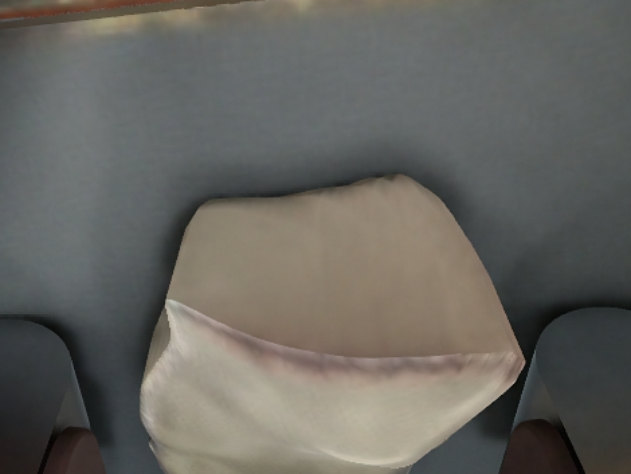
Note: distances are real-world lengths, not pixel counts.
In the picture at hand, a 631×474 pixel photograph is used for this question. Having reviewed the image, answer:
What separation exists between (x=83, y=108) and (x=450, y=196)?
44 millimetres

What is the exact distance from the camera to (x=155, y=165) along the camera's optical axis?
97 mm

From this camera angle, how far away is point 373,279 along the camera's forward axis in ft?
0.27

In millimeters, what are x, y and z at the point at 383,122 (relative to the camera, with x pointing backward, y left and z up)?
(-95, -7, 13)

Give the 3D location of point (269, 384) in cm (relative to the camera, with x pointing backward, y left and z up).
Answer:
(-8.1, 0.4, -1.4)

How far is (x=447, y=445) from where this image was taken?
0.14 m

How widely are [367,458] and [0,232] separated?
5.3 cm

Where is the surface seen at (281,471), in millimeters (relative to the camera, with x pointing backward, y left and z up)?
(-113, 5, -32)

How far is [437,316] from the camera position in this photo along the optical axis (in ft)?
0.25

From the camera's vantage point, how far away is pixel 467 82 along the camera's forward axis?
0.09 meters

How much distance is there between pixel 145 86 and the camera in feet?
0.30

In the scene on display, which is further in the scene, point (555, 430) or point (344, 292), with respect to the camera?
point (555, 430)

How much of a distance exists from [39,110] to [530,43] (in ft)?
0.17

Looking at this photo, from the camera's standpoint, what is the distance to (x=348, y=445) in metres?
0.08

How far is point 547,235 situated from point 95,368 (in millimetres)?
65

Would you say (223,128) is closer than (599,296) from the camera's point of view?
Yes

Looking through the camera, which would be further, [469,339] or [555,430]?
[555,430]

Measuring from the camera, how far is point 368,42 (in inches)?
3.49

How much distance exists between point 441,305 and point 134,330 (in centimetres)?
5.3

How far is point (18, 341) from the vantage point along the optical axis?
0.11 meters

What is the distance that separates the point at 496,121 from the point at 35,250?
0.06m
